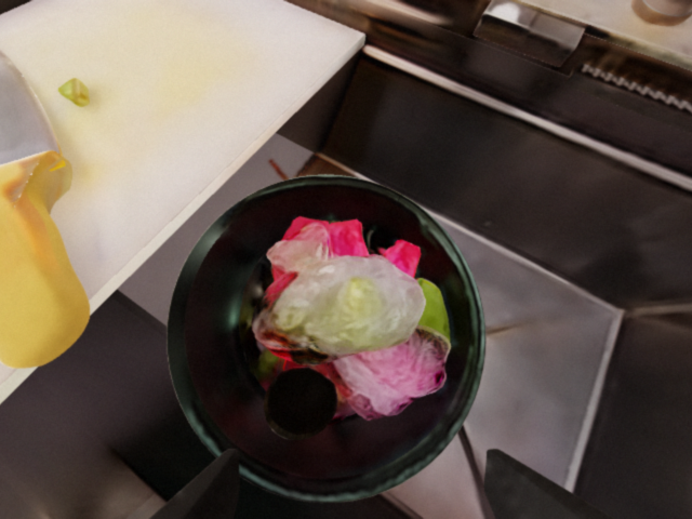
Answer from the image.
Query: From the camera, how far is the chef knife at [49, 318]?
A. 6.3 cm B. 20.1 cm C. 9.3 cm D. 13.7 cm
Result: C.
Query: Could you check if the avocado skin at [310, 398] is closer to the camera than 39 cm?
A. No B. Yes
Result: B.
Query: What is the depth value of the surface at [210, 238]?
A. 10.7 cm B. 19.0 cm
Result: B.
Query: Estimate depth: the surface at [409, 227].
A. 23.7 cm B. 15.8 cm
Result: A.
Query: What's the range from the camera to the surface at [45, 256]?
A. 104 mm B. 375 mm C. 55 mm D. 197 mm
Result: A.
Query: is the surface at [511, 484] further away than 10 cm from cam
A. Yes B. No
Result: B.
